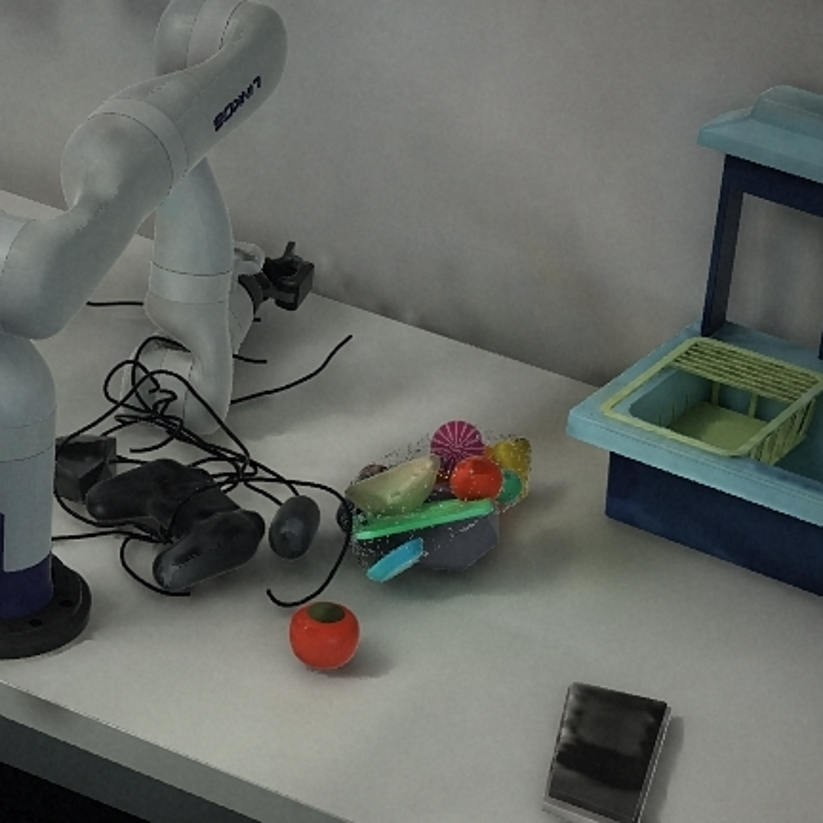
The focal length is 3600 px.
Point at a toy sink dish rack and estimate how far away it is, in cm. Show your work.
Pixel: (759, 370)
Edges: (642, 373), (809, 426)
Apparent span = sqrt((809 - 642)^2 + (426 - 373)^2) = 175 px
Physical span: about 15.9 cm
Distance = focal length * physical span / apparent span = 3600 * 15.9 / 175 = 327.1 cm
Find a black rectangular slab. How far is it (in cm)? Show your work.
Pixel: (578, 783)
Edges: (554, 747), (655, 770)
Apparent span = sqrt((655 - 554)^2 + (770 - 747)^2) = 104 px
Physical span: about 7.9 cm
Distance = focal length * physical span / apparent span = 3600 * 7.9 / 104 = 273.5 cm
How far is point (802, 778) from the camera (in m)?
2.797
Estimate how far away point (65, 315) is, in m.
2.776
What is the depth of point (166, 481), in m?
3.047
